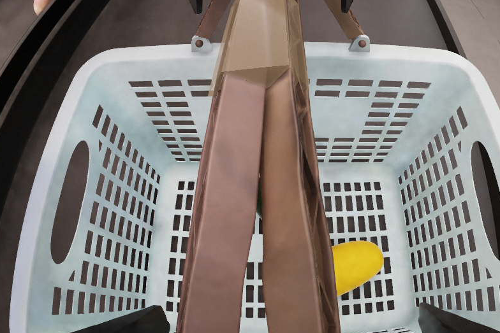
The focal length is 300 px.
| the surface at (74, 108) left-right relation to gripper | Left |
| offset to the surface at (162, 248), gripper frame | 16 cm left, 8 cm down, 28 cm forward |
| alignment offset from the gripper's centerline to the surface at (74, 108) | 19 cm left, 8 cm up |
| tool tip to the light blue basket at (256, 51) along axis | 1 cm |
